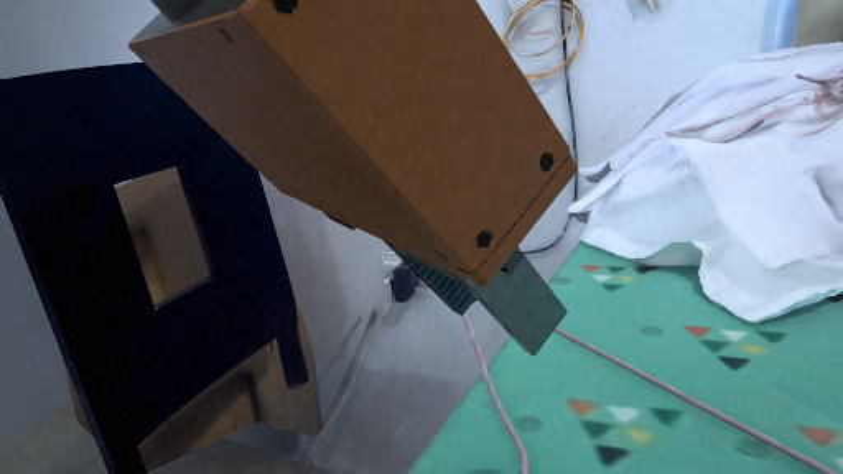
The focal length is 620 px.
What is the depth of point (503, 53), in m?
0.146
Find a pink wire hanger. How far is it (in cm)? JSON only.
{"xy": [789, 451], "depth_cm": 30.1}
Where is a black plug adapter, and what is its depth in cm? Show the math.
Pixel: (405, 293)
Edges: (402, 266), (402, 302)
Apparent span = 302 − 266 = 36 px
Actual span ≈ 7.4 cm
Distance from the camera = focal length × actual span ÷ apparent span = 620 × 7.4 ÷ 36 = 127.4 cm
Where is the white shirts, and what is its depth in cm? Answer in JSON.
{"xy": [814, 69], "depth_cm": 62.0}
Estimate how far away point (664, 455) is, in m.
0.312
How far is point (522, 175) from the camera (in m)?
0.157
